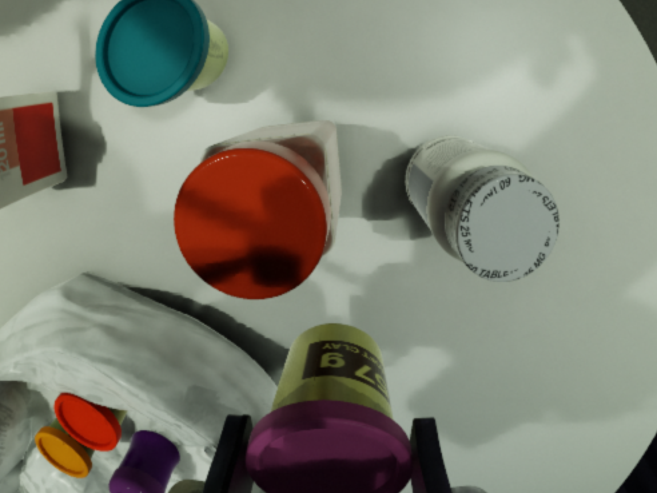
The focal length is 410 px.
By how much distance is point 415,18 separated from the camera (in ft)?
0.578

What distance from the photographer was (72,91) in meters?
0.197

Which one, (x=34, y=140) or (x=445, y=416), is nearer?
(x=34, y=140)

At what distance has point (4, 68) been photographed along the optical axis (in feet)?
0.625

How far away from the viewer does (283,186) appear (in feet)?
0.335

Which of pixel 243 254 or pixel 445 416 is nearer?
pixel 243 254

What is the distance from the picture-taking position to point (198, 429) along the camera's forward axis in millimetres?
177

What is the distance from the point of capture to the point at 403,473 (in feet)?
0.345

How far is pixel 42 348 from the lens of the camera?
0.604 feet

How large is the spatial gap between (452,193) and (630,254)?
168 millimetres

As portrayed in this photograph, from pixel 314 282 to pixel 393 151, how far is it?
86 millimetres

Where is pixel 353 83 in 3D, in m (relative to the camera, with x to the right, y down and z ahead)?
(0.011, -0.081, 0.191)

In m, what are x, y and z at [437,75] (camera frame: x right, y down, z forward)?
(0.053, -0.086, 0.186)

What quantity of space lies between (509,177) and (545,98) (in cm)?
10.4

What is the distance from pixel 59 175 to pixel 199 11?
0.462ft

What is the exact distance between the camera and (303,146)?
0.395ft

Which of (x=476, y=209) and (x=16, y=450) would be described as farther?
(x=16, y=450)
